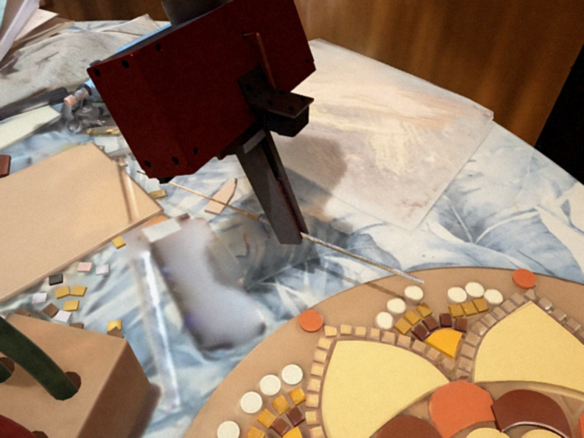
**Question:** Ranking the thin skewer @ (314,240) and the flat beige board @ (90,191) by distance from the camera, which comes out farther? Tell me briefly.
**Answer:** The flat beige board, it's more distant.

**Question:** Ranking the point at (35,32) and the point at (429,305) by distance from the camera, which comes out farther? Tell me briefly.
**Answer:** The point at (35,32), it's more distant.

**Question:** Ranking the white tile strip @ (12,134) and the point at (239,137) by distance from the camera, which comes out farther? Tell me briefly.
**Answer:** The white tile strip @ (12,134), it's more distant.

**Question:** Ranking the point at (409,412) and the point at (381,83) by distance from the camera, which comes out farther? Tell me briefly.
**Answer:** The point at (381,83), it's more distant.

**Question:** Ranking the point at (58,224) and the point at (534,374) by distance from the camera, which comes out farther? Tell me briefly.
**Answer:** The point at (58,224), it's more distant.

**Question:** For the log: distance between the thin skewer @ (314,240) and the white tile strip @ (12,134)? Tell me briefly.
**Answer:** Just about 37.4 centimetres.

**Question:** how far between the flat beige board @ (90,191) and the point at (239,137)
Tell me briefly.
**Answer:** Around 23.1 centimetres.

**Question:** What's the straight distance from the point at (35,32) over to the point at (534,374)? Tell me briefly.
**Answer:** Around 67.5 centimetres.

